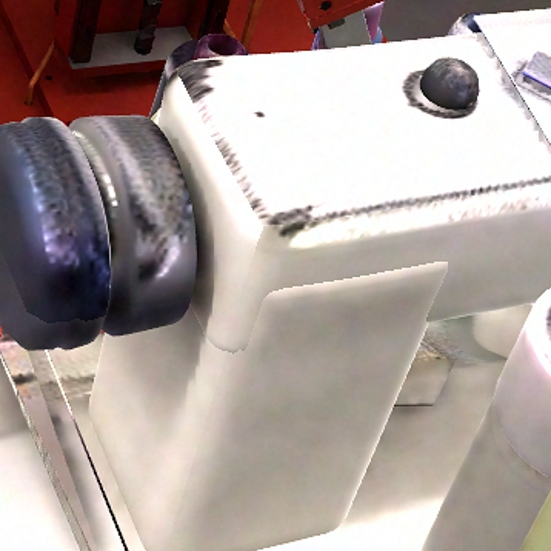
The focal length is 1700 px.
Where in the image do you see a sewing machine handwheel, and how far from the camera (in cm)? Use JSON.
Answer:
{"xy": [82, 196], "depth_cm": 56.0}

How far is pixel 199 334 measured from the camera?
615mm

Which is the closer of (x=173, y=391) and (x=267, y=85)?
(x=267, y=85)

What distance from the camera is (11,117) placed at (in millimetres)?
1463

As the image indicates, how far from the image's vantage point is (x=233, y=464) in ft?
2.154

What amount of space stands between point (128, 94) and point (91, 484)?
0.811 metres

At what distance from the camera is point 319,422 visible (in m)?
0.659

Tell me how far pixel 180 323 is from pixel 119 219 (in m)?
0.072

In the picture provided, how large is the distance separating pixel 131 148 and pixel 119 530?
0.653ft

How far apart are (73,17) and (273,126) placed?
0.864 m

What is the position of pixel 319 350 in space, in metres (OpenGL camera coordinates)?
(0.016, -0.027, -0.620)

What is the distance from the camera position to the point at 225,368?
24.11 inches

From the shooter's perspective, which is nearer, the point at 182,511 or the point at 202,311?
the point at 202,311

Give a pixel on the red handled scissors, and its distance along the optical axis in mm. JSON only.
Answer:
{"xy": [45, 445], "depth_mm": 721}

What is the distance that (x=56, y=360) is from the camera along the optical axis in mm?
764

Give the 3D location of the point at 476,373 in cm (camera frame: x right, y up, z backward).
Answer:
(9.6, -4.7, -81.5)

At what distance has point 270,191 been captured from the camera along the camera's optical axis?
56.7 cm

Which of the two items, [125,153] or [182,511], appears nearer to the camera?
[125,153]

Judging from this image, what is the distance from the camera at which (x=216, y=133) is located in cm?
58.2
